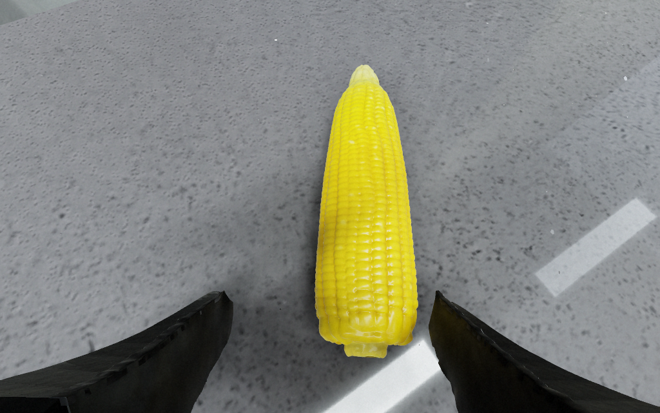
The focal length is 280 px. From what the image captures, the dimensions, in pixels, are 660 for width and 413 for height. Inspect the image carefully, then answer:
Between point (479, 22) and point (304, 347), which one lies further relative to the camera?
point (479, 22)

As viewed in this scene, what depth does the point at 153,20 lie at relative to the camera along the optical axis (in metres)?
0.232

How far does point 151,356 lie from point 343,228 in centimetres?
7.7

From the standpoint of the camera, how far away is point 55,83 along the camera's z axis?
8.13 inches

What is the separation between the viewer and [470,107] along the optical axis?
0.198 meters

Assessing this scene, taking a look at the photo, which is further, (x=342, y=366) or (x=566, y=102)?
(x=566, y=102)

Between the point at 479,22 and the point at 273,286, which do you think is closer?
the point at 273,286

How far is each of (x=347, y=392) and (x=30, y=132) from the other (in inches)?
10.27

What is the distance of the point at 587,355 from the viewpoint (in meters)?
0.140

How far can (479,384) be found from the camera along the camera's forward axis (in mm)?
80

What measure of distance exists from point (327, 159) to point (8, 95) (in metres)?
0.244

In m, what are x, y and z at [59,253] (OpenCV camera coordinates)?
(-0.154, 0.027, 0.159)

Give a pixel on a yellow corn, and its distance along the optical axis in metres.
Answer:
[362,131], 0.141 metres

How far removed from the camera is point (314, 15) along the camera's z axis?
0.235 m

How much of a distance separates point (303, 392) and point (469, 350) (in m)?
0.085

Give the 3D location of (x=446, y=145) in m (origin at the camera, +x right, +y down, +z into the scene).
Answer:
(0.078, -0.041, 0.186)

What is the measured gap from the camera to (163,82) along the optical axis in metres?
0.207

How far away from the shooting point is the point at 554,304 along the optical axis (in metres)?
0.149
